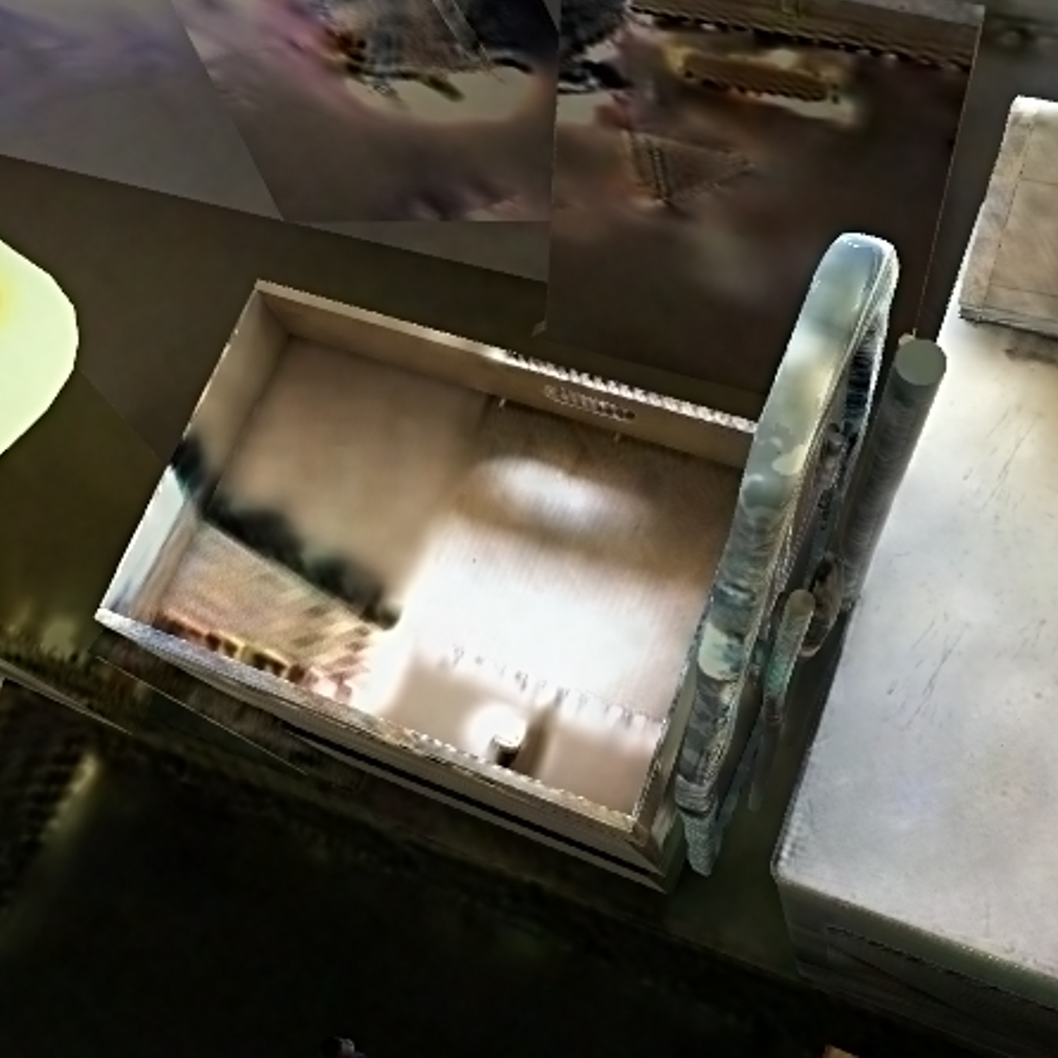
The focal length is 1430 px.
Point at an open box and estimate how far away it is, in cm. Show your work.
Position in the image: (581, 569)
Opposite edges: (368, 736), (516, 354)
Size in the image = √((516 − 368)² + (736 − 354)²) = 410 px
Actual size ≈ 35.2 cm
Depth = focal length × actual size ÷ size in the image = 1430 × 35.2 ÷ 410 = 122.8 cm
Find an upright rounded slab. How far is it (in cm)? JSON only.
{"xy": [816, 407], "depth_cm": 72.9}
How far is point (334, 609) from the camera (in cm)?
130.2
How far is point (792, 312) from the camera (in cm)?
203.1
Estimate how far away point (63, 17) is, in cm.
227.7
